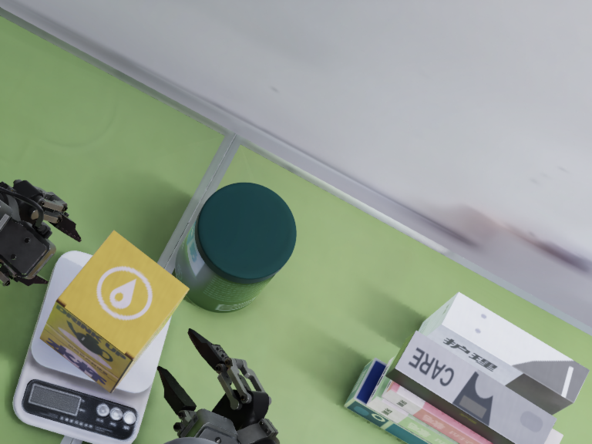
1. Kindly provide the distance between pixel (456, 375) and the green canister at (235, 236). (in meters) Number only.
0.27
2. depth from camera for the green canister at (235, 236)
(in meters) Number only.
2.06
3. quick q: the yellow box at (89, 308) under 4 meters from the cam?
yes
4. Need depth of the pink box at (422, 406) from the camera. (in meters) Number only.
2.09
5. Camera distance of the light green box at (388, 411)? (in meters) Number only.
2.14
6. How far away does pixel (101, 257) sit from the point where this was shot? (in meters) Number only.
1.98
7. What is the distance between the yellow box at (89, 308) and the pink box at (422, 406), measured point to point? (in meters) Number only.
0.37
